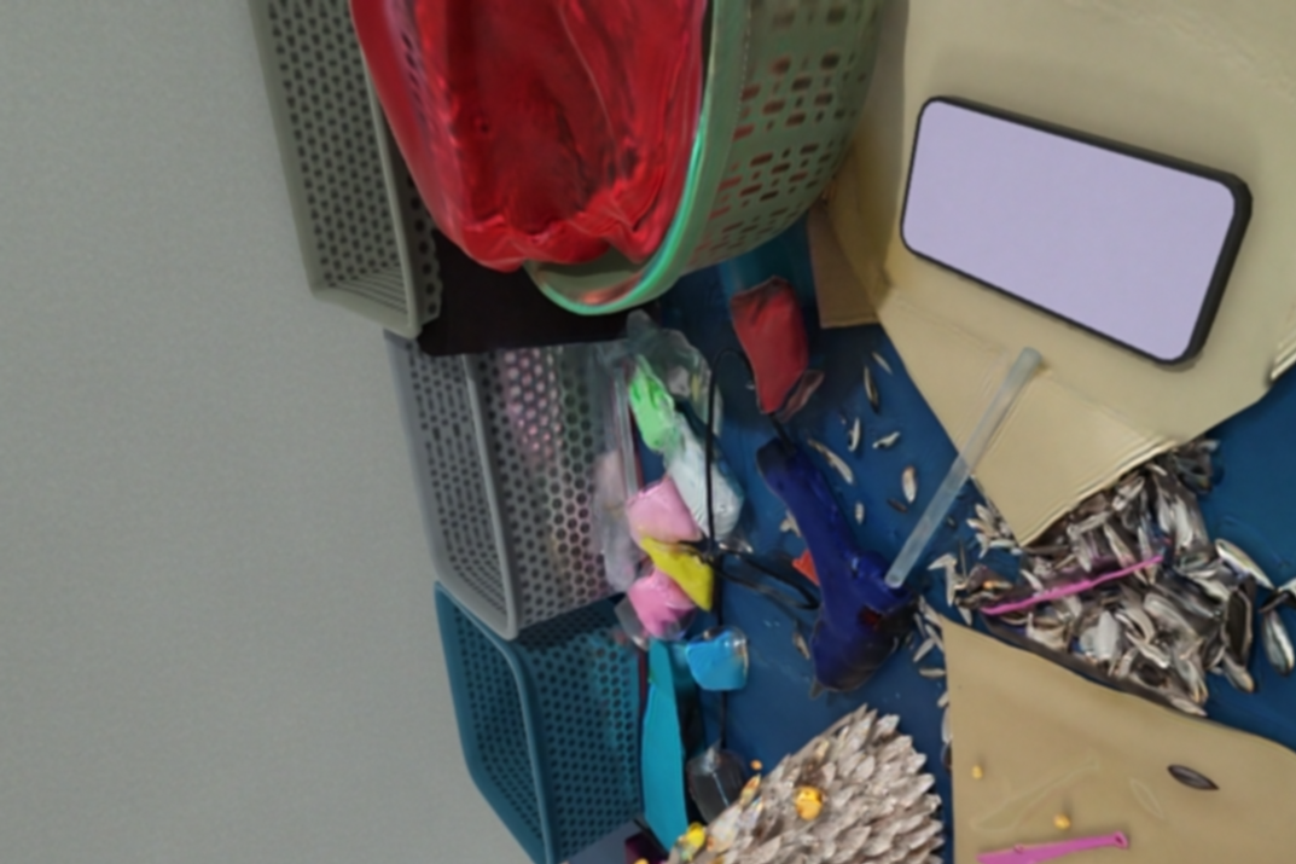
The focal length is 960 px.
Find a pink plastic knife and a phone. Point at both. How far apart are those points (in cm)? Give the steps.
Pink plastic knife: at (1026, 858), depth ≈ 47.5 cm
Phone: at (1091, 251), depth ≈ 35.2 cm
Difference across the image ≈ 27.0 cm
Depth difference = 47.5 − 35.2 = 12.3 cm
Distance = √(difference across the image² + depth difference²) = √(27.0² + 12.3²) = 29.7 cm
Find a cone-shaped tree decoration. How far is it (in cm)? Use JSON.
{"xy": [871, 794], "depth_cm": 51.8}
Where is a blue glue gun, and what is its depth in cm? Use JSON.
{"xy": [846, 570], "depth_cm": 50.3}
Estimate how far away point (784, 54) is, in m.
0.367
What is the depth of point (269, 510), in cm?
85.8
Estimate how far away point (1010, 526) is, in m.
0.421
